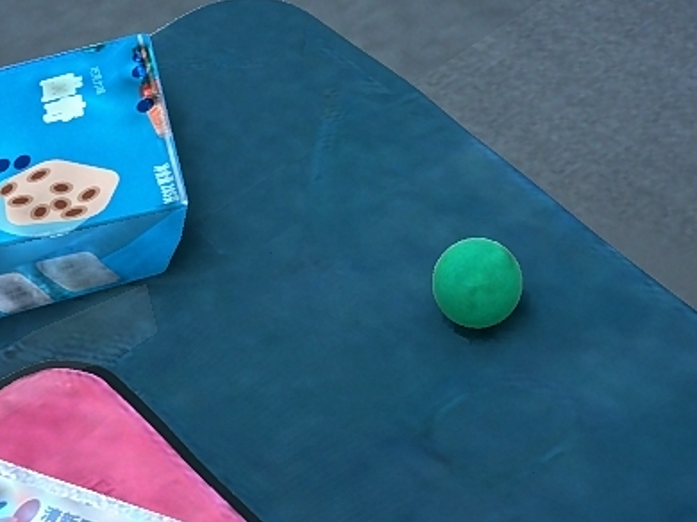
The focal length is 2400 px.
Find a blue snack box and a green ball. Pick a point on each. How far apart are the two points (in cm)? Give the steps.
Blue snack box: at (67, 127), depth ≈ 144.6 cm
Green ball: at (485, 269), depth ≈ 133.0 cm
Difference in the image plane ≈ 25.9 cm
Depth difference = 144.6 - 133.0 = 11.6 cm
Total distance = √(difference in the image plane² + depth difference²) = √(25.9² + 11.6²) = 28.4 cm
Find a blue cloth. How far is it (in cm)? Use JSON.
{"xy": [124, 331], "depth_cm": 139.3}
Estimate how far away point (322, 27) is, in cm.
156.2
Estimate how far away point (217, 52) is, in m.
1.56
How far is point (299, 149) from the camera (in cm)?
148.4
